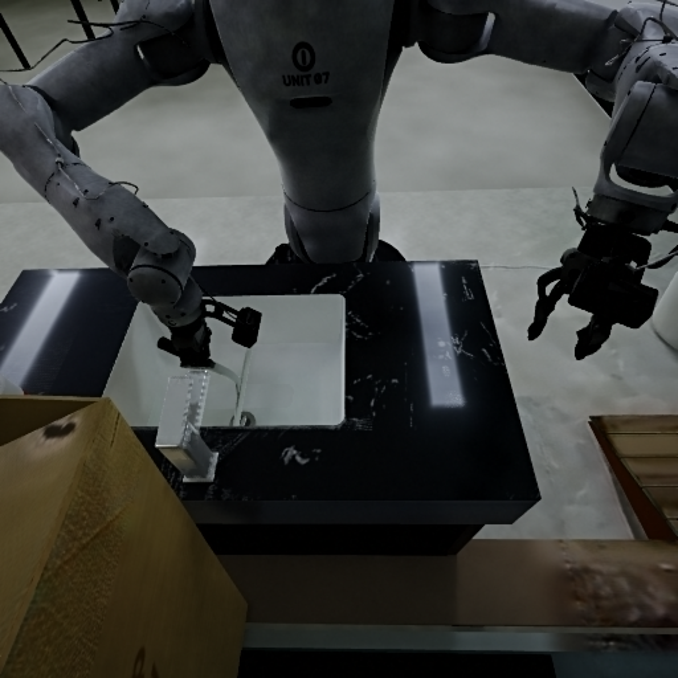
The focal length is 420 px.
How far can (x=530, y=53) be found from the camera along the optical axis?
0.664 meters

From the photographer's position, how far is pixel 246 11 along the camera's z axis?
622 mm

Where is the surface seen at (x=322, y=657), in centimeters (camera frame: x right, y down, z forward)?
(-3.8, 72.7, 96.5)

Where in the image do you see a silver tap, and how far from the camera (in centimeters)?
(203,461), 62.0 centimeters

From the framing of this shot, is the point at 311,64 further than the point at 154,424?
No

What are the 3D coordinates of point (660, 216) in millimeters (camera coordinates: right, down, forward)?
(329, -126, 434)

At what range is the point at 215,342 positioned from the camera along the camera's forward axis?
0.993 m

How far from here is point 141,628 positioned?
19.08 inches

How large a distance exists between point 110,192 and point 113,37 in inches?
10.85

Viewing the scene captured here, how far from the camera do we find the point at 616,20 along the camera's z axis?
0.608 m

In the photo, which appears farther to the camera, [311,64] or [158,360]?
[158,360]

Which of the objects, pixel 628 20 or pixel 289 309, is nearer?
pixel 628 20

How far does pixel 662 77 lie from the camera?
1.356 ft

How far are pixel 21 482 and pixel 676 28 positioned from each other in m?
0.931

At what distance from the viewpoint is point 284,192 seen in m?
0.995

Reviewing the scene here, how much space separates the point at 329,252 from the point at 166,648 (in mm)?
829

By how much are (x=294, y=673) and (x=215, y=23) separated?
1.278 meters

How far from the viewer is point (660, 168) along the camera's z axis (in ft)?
1.405
